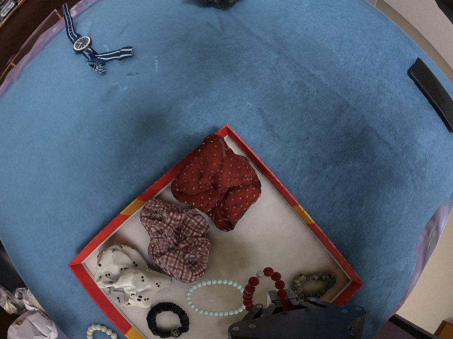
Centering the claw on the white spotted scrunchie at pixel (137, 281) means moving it 13.8 cm to the left and 0.1 cm up.
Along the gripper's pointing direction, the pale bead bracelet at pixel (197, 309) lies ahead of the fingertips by 6.9 cm.
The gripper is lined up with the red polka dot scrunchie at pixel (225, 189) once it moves 4.8 cm to the left and 10.1 cm up.
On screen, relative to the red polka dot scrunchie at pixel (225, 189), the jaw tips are lower.
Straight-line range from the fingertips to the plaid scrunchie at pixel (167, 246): 13.0 cm.
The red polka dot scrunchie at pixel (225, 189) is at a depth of 23.0 cm.
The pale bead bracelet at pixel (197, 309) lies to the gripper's left.
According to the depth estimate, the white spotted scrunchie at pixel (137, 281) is 19.2 cm from the camera.
